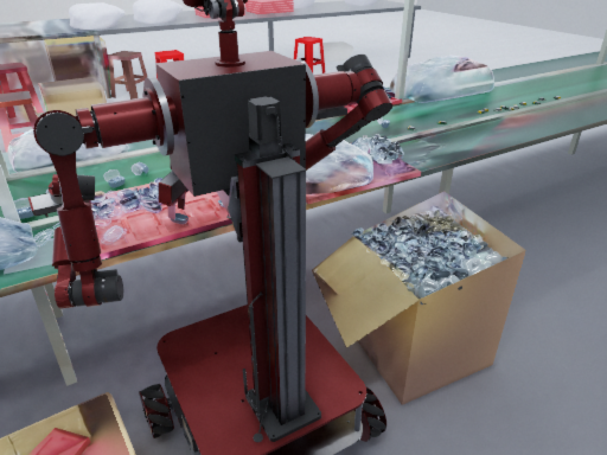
Input: How far do you reckon pixel (291, 61) is from the clear bag at (447, 72) in m?
Output: 1.96
Input: The clear bag at (447, 72) or pixel (195, 348): which one is nearer the camera?
Output: pixel (195, 348)
Input: Measure the straight-line distance from pixel (195, 348) to pixel (420, 331). (Unit: m)
Output: 0.79
Input: Tell which is farther away: pixel (217, 429) or pixel (365, 232).
Output: pixel (365, 232)
